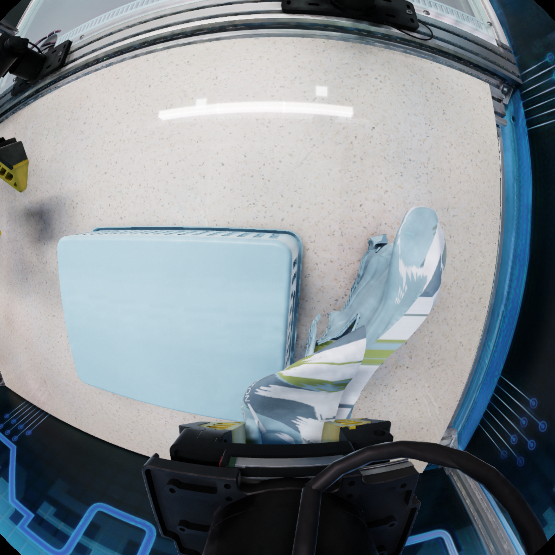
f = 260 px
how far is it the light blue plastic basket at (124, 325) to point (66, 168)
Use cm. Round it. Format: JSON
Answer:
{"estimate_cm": 29}
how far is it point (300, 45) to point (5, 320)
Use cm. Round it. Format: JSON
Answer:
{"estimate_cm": 78}
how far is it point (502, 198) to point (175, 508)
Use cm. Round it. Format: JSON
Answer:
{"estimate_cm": 52}
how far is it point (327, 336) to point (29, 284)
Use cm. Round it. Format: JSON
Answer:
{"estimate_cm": 53}
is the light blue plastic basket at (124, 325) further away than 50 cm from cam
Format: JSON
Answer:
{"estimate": false}
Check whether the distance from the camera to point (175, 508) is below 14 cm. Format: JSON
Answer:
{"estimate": true}
